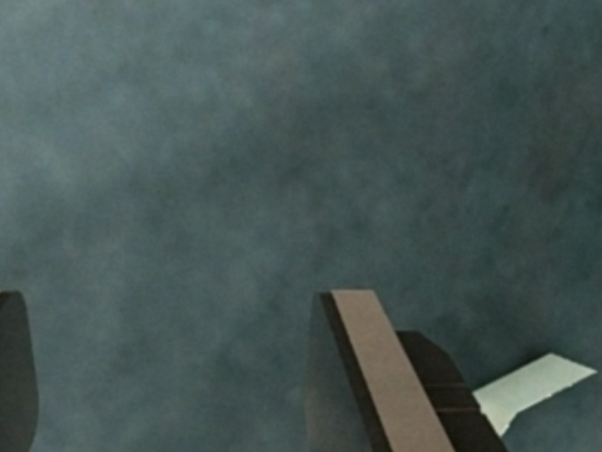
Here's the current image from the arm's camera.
**Question:** Need to know if pixel (80,179) is further from the camera than the strip at (540,375).
**Answer:** No.

**Question:** Depth reading at pixel (86,17)? Report lengths in inches. Round it.
**Answer:** 6 inches.

**Question:** I want to know how far pixel (230,182) is from the camera. Report lengths in inches. Round it.
**Answer:** 7 inches.

**Question:** What depth does the camera see pixel (521,257) at? Report lengths in inches. Round it.
**Answer:** 8 inches.

**Question:** What's the camera depth reading for pixel (225,262)? Report lengths in inches. Round it.
**Answer:** 7 inches.

**Question:** In this image, which is closer: pixel (32,22) or pixel (471,54)?
**Answer:** Pixel (32,22).

**Question:** What's the 3D distance pixel (225,262) to pixel (32,22)? Report lengths in inches. Round it.
**Answer:** 3 inches.

